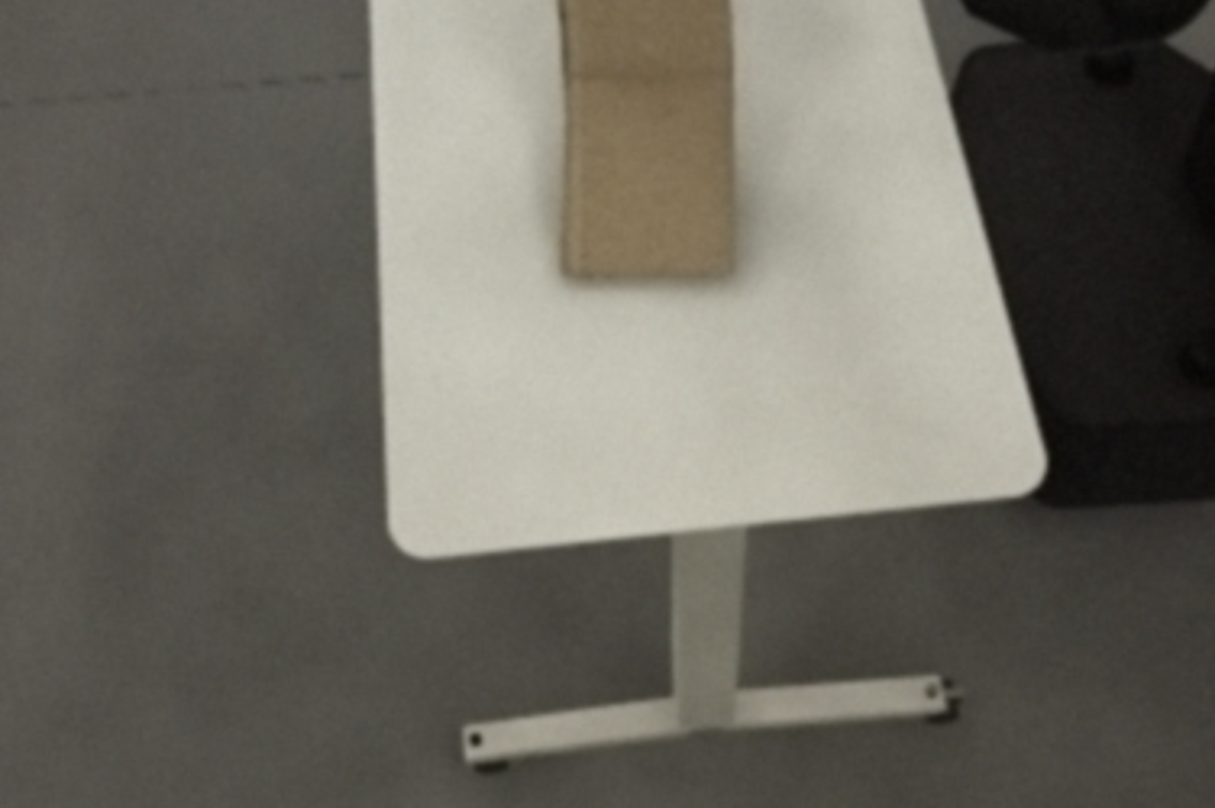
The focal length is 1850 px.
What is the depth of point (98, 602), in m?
2.475
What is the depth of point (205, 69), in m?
3.022
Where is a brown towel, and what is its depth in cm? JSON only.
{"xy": [676, 195], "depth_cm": 179.9}
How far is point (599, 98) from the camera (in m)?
1.829
